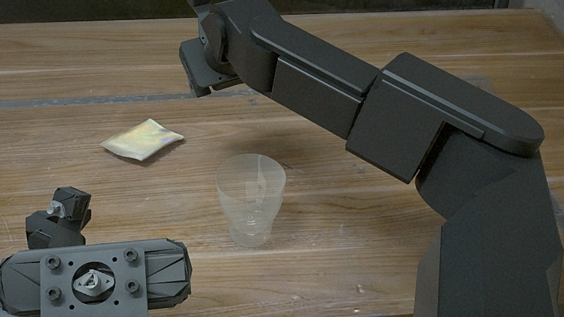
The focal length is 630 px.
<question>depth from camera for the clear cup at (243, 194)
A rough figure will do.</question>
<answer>0.87 m</answer>
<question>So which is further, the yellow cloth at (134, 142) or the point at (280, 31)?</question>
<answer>the yellow cloth at (134, 142)</answer>
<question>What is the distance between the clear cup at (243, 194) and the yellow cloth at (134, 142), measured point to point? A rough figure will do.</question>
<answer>0.22 m</answer>
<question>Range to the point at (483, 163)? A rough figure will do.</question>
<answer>0.59 m</answer>
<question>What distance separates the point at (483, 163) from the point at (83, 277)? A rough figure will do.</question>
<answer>0.41 m</answer>
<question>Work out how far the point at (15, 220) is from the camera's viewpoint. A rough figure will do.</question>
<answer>0.88 m</answer>
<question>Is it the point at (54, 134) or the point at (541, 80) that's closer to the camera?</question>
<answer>the point at (54, 134)</answer>
